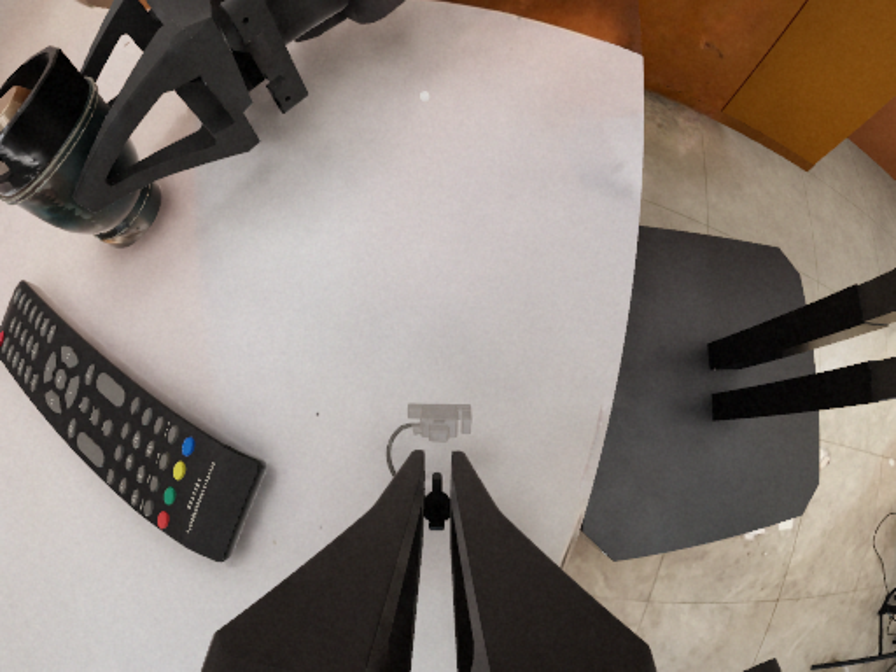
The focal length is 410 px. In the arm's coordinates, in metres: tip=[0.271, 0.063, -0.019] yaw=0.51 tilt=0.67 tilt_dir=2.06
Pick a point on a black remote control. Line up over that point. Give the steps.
Black remote control: at (147, 427)
Spot straight below the gripper: (437, 456)
Gap right in the image ≈ -0.113 m
Gap up in the image ≈ 0.003 m
Image right, in the arm's axes = (cos(yaw), sin(yaw)) = (cos(0.51), sin(0.51)) = (0.873, 0.488)
Image up, in the arm's axes = (-sin(yaw), cos(yaw)) = (-0.488, 0.873)
Move = gap right × image right + gap up × image up = -0.113 × (0.873, 0.488) + 0.003 × (-0.488, 0.873) = (-0.100, -0.053) m
New position = tip + move = (0.271, 0.063) + (-0.100, -0.053) = (0.171, 0.010) m
Length of the move = √((-0.100)² + (-0.053)²) = 0.113 m
Already lined up (within 0.02 m)? 0.113 ≥ 0.02, so no
